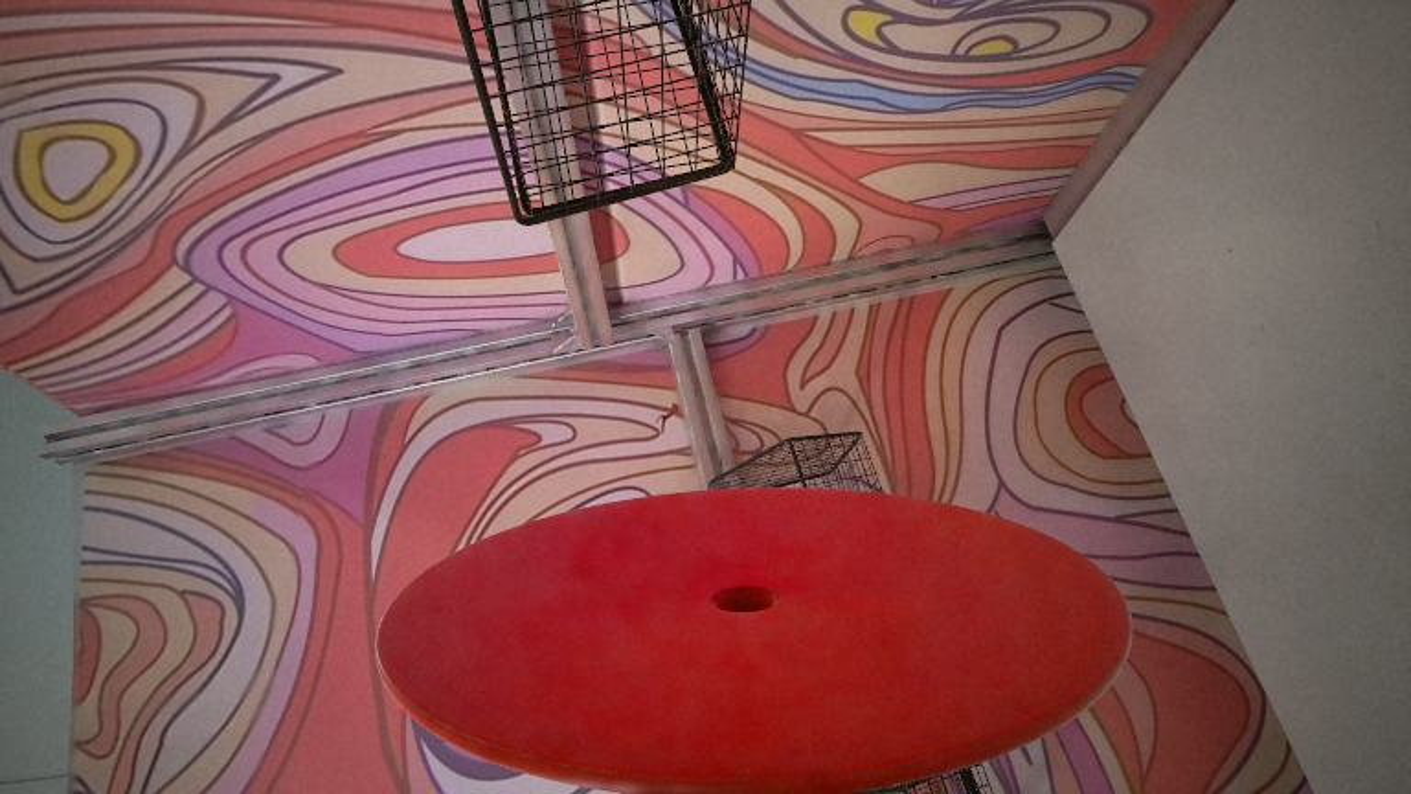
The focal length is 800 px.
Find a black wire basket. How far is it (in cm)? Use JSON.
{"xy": [717, 127], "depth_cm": 32.3}
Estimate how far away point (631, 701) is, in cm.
6.2
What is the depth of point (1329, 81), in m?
0.457
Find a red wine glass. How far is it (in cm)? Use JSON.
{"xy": [596, 607], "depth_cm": 8.5}
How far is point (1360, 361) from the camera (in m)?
0.475
